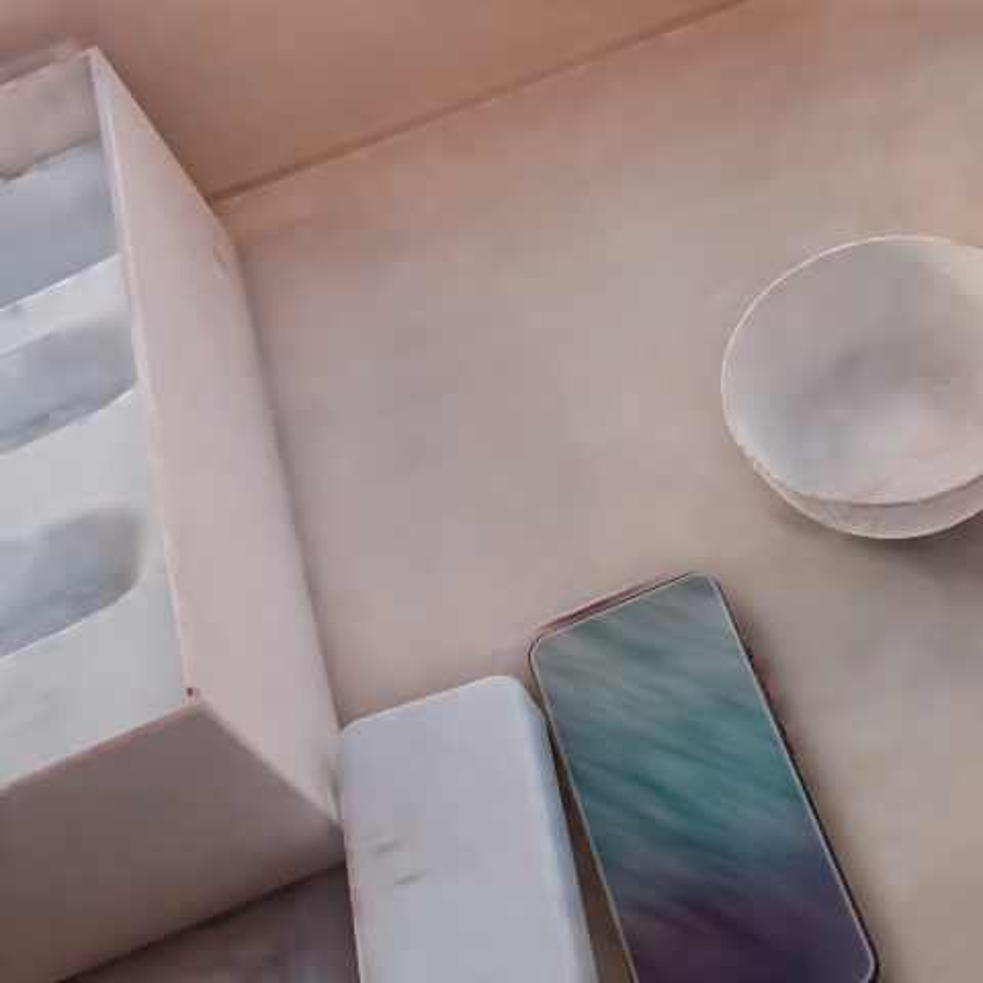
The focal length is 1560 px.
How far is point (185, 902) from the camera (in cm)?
54.2
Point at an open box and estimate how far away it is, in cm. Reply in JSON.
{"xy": [205, 803], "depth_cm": 49.6}
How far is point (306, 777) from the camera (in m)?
0.524
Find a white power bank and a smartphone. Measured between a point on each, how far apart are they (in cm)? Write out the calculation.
White power bank: pixel (459, 814), depth ≈ 52.1 cm
Smartphone: pixel (703, 855), depth ≈ 51.4 cm
Difference in the image plane ≈ 8.2 cm
Depth difference = 52.1 − 51.4 = 0.7 cm
Total distance = √(difference in the image plane² + depth difference²) = √(8.2² + 0.7²) = 8.2 cm
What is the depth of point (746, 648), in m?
0.551
